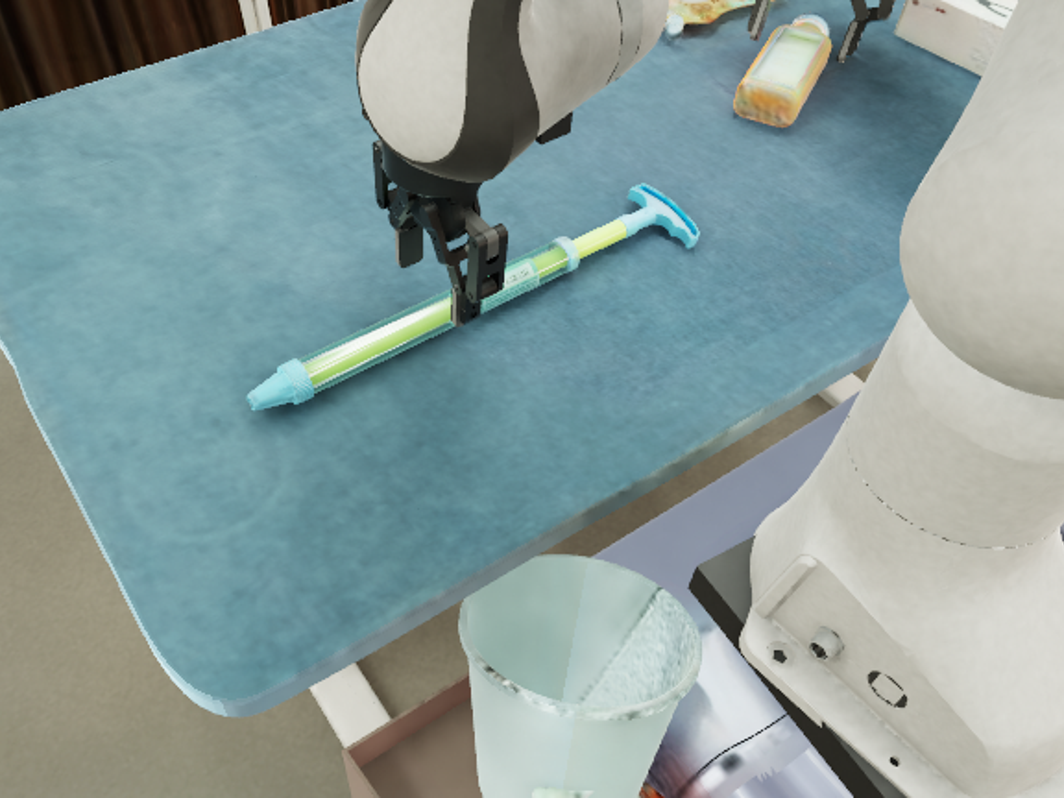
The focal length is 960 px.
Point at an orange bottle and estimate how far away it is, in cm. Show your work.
Location: (758, 91)
Endpoints: (757, 57), (812, 88)
Size in pixels = sqrt((812 - 757)^2 + (88 - 57)^2) = 63 px
Actual size ≈ 6.2 cm
Distance from the camera = focal length * actual size / size in pixels = 960 * 6.2 / 63 = 94.5 cm
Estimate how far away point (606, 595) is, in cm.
89.8
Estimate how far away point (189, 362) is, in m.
0.74
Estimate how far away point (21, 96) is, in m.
1.36
